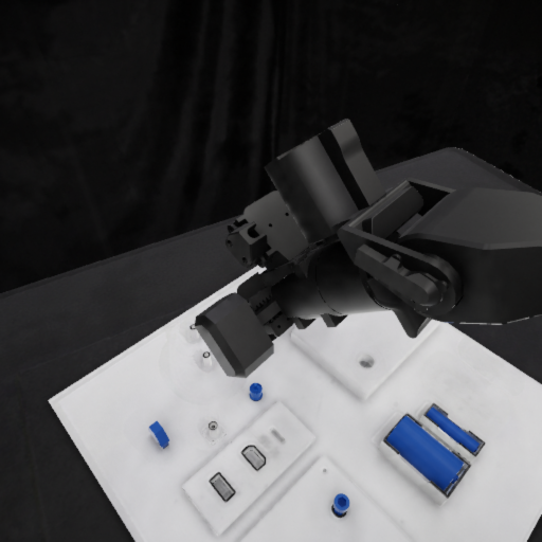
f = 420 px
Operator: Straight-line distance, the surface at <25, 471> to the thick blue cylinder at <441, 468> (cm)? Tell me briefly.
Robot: Somewhere around 36.6 centimeters.
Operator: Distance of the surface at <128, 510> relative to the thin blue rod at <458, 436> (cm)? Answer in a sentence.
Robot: I'd say 29.9 centimeters.
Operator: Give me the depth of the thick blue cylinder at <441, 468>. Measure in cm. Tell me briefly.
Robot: 35.4 centimeters, roughly.
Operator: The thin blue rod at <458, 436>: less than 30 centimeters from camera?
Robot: No
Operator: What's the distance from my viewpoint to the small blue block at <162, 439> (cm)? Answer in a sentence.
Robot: It's about 38.1 centimeters away.
